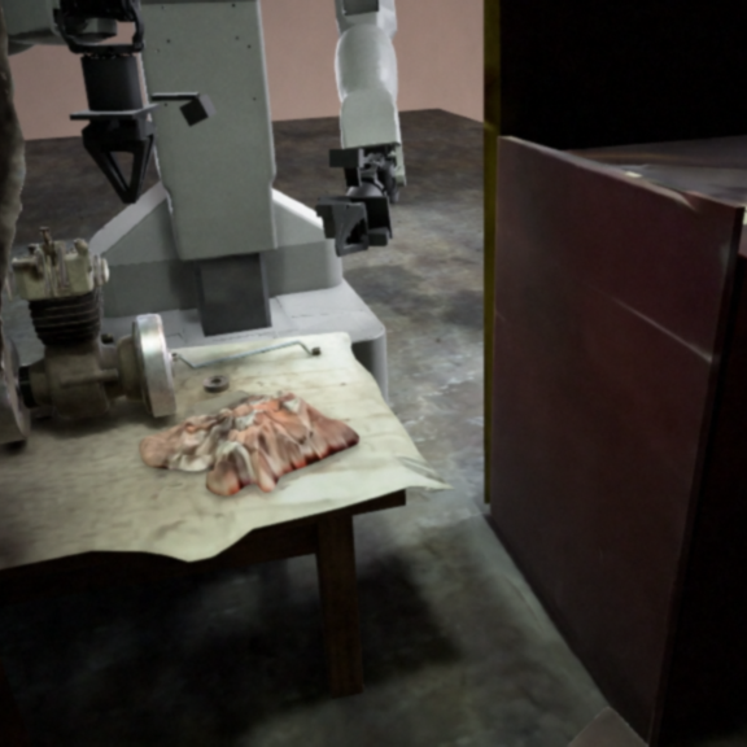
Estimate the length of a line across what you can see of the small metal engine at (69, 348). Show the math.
True size ≈ 22.7 cm
Edge pixels: (48, 227), (81, 417)
Size in the image = √((81 − 48)² + (417 − 227)²) = 193 px
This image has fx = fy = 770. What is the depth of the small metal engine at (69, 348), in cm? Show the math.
Depth = focal length × true size / size in the image = 770 × 22.7 / 193 = 90.6 cm
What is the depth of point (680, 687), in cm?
84.8
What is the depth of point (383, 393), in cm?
141.0
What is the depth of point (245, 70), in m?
1.200
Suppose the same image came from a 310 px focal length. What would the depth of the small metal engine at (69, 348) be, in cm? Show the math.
Depth = focal length × true size / size in the image = 310 × 22.7 / 193 = 36.5 cm
